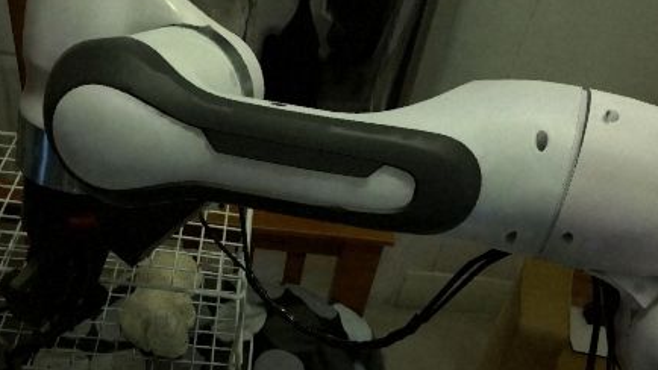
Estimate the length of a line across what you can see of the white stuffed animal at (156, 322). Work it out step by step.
Actual size ≈ 9.9 cm
Edge pixels: (120, 318), (191, 327)
Size in the image = √((191 − 120)² + (327 − 318)²) = 72 px
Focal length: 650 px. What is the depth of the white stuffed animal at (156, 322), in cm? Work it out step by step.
Distance = focal length × actual size ÷ size in the image = 650 × 9.9 ÷ 72 = 89.4 cm
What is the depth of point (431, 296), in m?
2.389
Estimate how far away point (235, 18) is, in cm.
201.9
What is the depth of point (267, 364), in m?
1.119
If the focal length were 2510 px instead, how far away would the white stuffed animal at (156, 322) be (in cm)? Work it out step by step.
Distance = focal length × actual size ÷ size in the image = 2510 × 9.9 ÷ 72 = 345.1 cm
